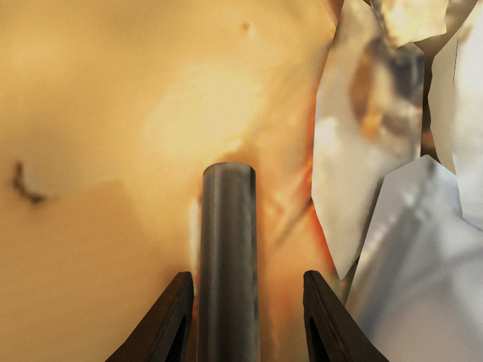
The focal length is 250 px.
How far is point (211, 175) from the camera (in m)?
0.110
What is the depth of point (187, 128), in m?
0.140
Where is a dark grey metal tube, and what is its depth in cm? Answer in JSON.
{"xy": [226, 290], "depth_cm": 9.8}
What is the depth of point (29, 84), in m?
0.133
